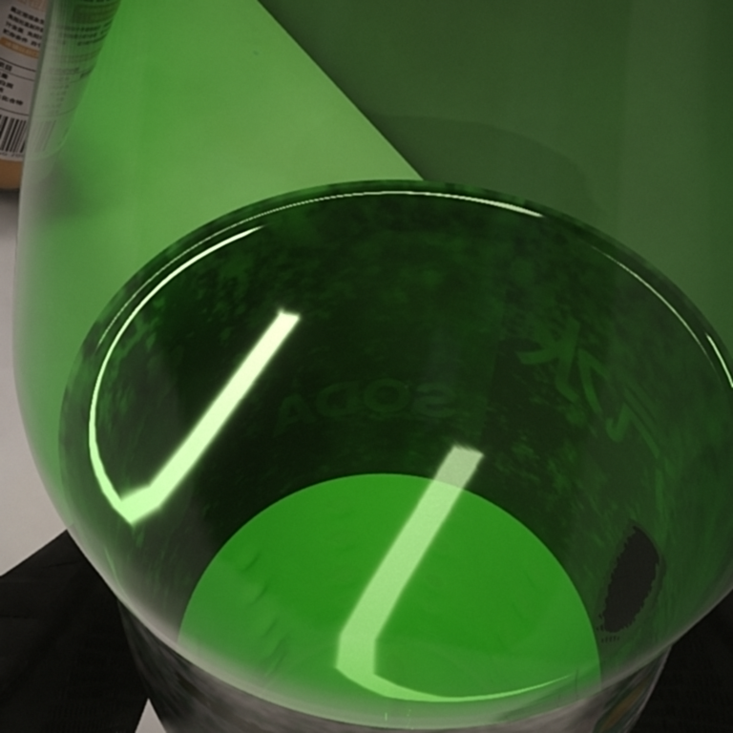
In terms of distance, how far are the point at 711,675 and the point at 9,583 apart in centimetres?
7.3

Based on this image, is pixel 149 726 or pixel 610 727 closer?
pixel 610 727

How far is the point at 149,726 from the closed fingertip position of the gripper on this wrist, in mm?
150

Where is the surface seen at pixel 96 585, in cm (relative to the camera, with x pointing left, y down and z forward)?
(2.9, 2.4, 8.9)

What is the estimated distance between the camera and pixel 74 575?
0.286 feet

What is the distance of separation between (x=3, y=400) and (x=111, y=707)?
0.630ft

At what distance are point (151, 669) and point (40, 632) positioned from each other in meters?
0.011

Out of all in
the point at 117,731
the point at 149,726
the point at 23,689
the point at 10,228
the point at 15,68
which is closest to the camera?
the point at 23,689

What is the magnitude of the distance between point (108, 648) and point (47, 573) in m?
0.012

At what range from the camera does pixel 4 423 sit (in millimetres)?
260

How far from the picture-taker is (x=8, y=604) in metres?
0.081

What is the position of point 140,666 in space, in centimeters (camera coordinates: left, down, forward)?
(2.2, 2.9, 7.9)

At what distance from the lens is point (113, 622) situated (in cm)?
9.5

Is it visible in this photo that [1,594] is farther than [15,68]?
No

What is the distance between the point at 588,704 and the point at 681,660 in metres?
0.035

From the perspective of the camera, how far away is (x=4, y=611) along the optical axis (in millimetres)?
80

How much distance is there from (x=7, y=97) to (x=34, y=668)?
25.2 cm

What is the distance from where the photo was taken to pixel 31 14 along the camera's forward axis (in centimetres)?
25.4

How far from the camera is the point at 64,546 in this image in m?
0.094

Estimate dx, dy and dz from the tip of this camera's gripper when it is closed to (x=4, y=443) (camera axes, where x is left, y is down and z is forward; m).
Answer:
(0.116, 0.000, 0.133)

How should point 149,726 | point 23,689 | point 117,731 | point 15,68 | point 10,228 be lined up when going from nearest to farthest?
1. point 23,689
2. point 117,731
3. point 149,726
4. point 15,68
5. point 10,228

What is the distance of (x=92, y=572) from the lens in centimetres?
8.9

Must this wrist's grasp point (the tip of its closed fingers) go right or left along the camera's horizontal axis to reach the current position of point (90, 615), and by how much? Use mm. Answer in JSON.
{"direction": "left", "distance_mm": 32}

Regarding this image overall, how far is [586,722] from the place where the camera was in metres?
0.066

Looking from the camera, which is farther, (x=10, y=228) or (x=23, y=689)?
(x=10, y=228)

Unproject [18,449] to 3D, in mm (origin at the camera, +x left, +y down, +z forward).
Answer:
(109, 26, 258)

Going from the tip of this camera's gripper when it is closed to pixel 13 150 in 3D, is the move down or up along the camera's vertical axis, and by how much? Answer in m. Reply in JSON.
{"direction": "up", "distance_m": 0.102}
